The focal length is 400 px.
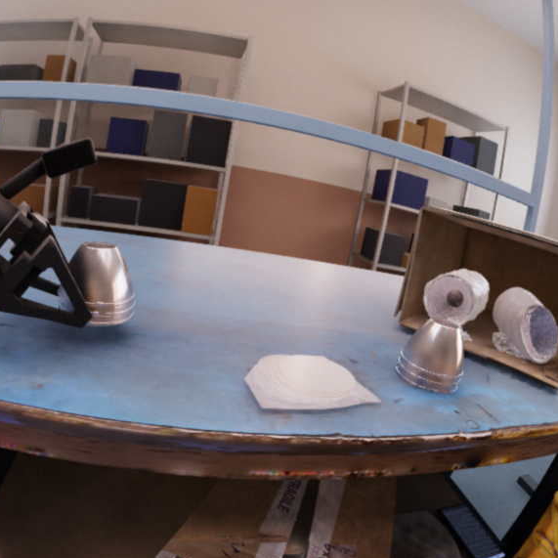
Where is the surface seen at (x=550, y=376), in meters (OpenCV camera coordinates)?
(0.355, 0.118, 0.422)

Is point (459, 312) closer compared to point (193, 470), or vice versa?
point (193, 470)

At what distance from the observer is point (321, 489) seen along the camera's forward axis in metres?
0.412

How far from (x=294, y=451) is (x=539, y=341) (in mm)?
434

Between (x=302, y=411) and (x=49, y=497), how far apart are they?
1.462ft

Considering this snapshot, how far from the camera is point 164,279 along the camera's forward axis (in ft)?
1.823

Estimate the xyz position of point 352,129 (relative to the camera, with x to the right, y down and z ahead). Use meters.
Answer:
(0.182, -0.356, 0.900)

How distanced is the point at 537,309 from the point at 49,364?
57.6 cm

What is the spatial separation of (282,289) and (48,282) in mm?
380

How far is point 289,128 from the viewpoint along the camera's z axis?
86.7cm

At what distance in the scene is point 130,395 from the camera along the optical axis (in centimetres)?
25.2

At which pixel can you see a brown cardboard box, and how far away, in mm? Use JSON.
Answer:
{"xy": [275, 557], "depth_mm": 302}

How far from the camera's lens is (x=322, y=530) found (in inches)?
13.81

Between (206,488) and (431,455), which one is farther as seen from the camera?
(206,488)

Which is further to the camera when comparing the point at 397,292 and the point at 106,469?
the point at 397,292

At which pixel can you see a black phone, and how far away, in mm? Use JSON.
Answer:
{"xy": [467, 536], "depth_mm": 534}

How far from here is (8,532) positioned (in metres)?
0.361

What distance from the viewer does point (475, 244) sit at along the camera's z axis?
0.764 m

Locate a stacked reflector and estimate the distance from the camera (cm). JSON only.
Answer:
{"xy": [96, 261], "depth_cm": 30.1}

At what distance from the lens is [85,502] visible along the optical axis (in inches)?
18.38
